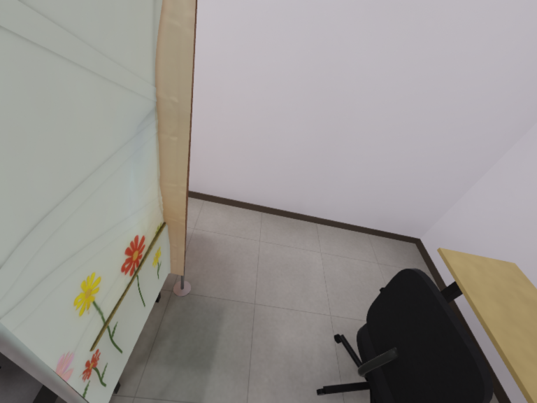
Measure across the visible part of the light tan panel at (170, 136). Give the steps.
Real size: about 12.1 cm
Endpoints: (158, 136), (189, 137)
Size in pixels = sqrt((189 - 158)^2 + (137 - 136)^2) = 31 px
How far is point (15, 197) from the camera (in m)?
0.43
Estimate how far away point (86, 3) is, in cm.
46.2
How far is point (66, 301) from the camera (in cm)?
63.4
